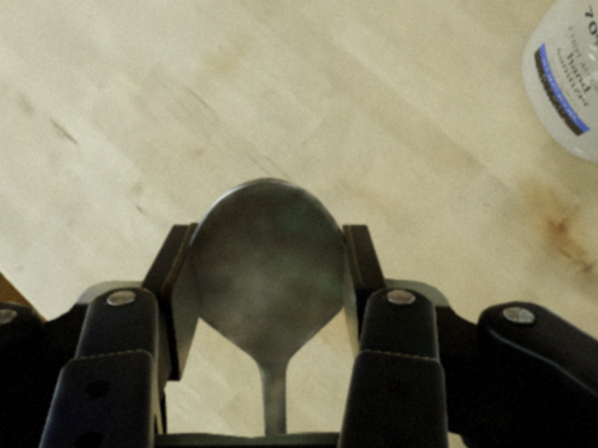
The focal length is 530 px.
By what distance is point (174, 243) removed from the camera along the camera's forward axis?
0.406 ft

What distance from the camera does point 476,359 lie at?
8.8 centimetres

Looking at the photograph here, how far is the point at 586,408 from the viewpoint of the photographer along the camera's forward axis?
0.074 m

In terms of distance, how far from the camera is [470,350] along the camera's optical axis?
3.55 inches

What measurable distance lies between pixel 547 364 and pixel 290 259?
0.223ft

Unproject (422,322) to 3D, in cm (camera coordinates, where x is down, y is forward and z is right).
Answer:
(1.6, 8.7, 2.0)

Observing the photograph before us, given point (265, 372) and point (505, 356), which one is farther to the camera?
point (265, 372)

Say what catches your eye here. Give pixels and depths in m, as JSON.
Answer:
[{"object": "spoon", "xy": [260, 286], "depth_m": 0.144}]

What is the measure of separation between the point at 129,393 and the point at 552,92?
0.312 metres

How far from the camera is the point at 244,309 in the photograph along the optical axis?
0.147 meters

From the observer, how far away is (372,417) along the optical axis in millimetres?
61

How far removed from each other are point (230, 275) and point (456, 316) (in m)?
0.060

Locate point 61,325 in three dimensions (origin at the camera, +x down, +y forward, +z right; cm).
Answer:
(1.8, 9.5, -4.3)

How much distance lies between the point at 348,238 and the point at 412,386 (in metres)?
0.062

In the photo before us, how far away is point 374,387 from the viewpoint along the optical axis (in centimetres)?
6.6

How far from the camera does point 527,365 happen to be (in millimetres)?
82

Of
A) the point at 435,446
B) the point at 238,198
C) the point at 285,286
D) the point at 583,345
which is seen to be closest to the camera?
the point at 435,446
